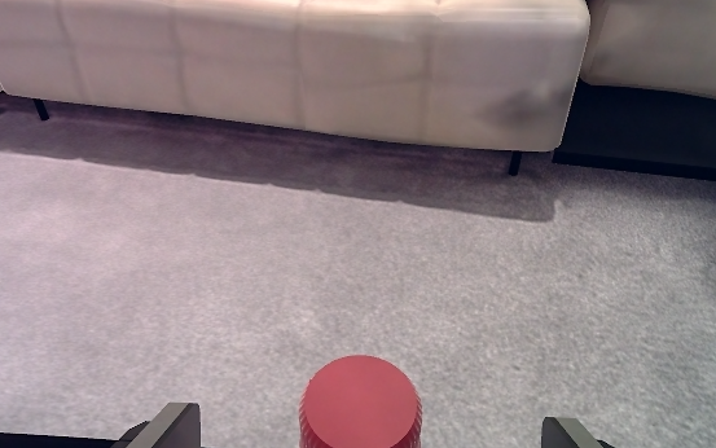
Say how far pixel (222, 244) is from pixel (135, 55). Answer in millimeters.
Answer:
Around 486 mm.
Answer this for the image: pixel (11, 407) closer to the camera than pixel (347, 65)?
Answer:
Yes
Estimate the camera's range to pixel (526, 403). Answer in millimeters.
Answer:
825 mm.
